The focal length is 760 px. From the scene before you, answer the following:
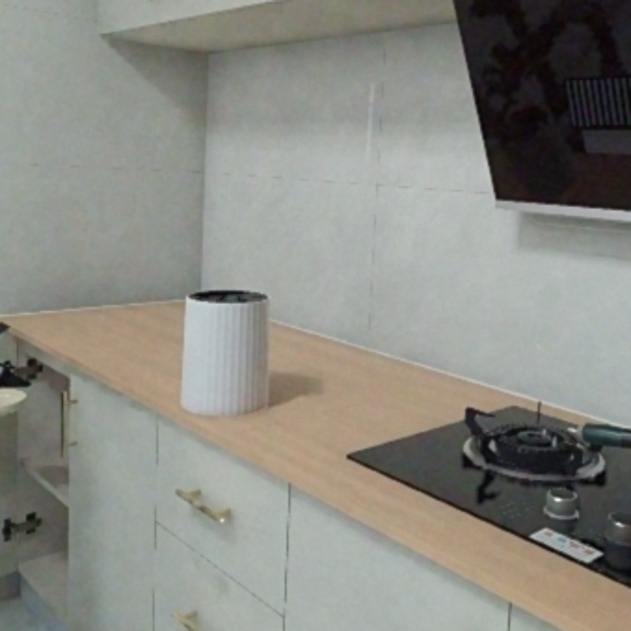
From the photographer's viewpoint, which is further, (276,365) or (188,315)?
(276,365)

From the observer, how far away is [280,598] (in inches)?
47.66

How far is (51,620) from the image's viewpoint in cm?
213.5

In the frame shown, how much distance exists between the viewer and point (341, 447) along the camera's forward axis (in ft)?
4.017

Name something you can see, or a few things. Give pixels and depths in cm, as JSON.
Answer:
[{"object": "drawer", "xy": [198, 589], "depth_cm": 140.9}, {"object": "white fluted container", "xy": [239, 354], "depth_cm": 135.2}, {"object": "cabinet door", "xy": [105, 447], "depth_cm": 167.5}]

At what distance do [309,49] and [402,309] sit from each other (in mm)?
737

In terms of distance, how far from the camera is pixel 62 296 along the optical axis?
2214 millimetres

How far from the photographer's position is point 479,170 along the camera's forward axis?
5.079ft

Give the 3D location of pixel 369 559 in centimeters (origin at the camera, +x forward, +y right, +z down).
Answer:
(103.7, 7.5, 32.0)

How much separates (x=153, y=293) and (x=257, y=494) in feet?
4.121

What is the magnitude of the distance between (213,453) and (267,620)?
0.275 m

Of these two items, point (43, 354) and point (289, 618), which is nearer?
point (289, 618)

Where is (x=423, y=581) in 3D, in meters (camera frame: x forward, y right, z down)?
(0.959, 0.136, 0.325)

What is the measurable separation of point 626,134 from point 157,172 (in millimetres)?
1522

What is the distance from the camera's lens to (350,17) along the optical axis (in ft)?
5.254

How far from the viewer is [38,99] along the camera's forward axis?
6.804 ft

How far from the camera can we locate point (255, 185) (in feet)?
7.204

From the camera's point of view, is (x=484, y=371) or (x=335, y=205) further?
(x=335, y=205)
